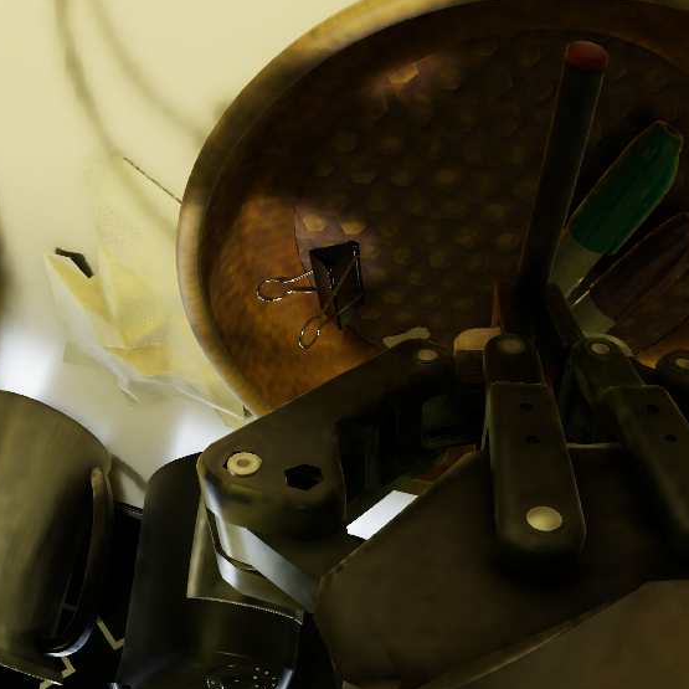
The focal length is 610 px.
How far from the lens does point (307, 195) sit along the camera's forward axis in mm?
219

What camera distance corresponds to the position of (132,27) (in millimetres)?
180

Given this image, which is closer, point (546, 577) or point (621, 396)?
point (546, 577)

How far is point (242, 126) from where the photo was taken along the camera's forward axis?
0.466ft

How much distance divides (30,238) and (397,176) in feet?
0.603

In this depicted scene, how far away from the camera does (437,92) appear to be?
0.594 feet

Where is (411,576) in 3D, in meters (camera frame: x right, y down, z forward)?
(0.008, 0.031, 0.076)

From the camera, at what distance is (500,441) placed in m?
0.091

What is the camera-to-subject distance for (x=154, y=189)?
9.13 inches

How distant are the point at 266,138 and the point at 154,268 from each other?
10.4 centimetres

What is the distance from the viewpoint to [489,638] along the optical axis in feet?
0.216

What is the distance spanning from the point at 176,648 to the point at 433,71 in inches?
13.13

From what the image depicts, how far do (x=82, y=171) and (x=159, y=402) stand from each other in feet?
0.573

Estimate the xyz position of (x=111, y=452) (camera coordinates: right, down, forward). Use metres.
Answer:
(-0.180, 0.086, 0.444)

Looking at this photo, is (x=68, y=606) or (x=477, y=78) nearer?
(x=477, y=78)

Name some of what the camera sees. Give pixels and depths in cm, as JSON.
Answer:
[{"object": "green capped marker", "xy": [646, 163], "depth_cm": 17.0}, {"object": "metal pitcher", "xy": [20, 483], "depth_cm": 36.2}, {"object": "pen", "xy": [584, 80], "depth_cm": 10.3}, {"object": "black container", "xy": [202, 685], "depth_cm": 33.0}, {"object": "black binder clip", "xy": [335, 281], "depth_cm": 23.0}]

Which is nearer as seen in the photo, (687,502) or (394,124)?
(687,502)

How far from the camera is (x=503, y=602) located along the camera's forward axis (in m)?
0.071
